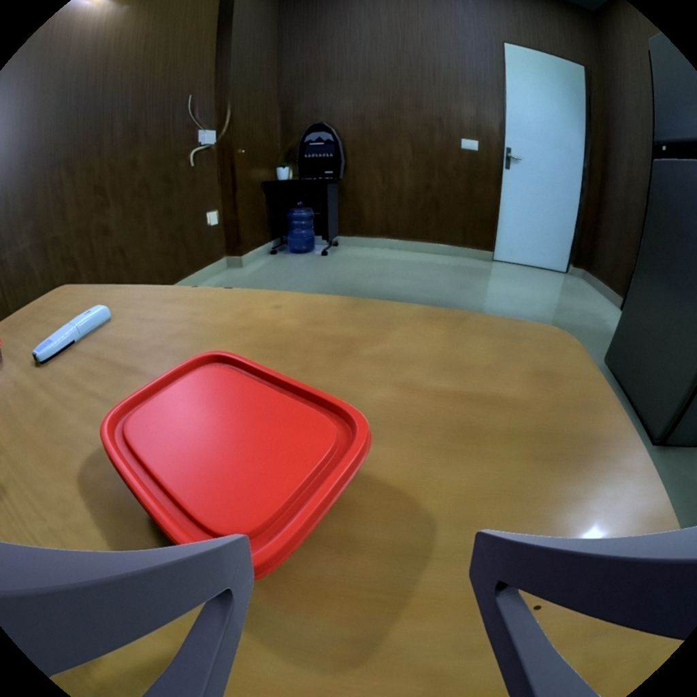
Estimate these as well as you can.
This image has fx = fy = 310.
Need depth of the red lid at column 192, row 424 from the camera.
Around 15.7 cm
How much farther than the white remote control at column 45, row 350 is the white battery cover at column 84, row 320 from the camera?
Around 6.5 cm
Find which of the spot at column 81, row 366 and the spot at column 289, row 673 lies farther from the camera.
The spot at column 81, row 366
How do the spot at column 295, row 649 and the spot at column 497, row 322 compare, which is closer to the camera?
The spot at column 295, row 649
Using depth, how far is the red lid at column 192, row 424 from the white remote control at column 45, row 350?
Around 36.3 cm
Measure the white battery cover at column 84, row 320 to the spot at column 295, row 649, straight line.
Around 49.3 cm
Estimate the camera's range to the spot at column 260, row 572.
Around 9.4 cm
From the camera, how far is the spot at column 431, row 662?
Around 8.5 cm
